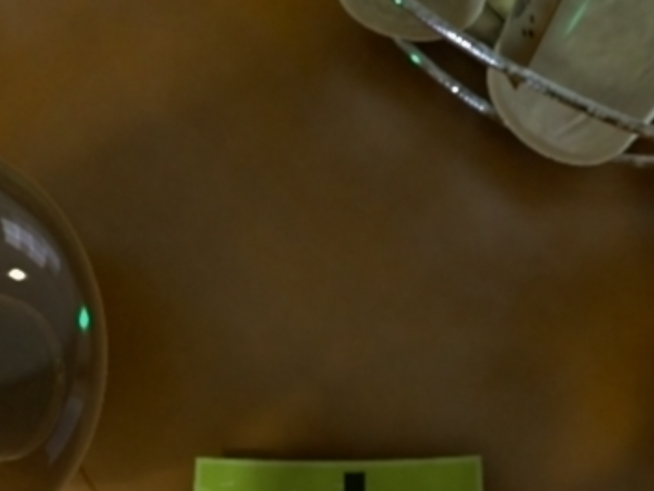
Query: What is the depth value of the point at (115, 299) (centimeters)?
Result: 12.3
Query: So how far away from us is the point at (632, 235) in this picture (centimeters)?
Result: 12.5
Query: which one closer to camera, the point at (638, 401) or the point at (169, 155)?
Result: point at (638, 401)
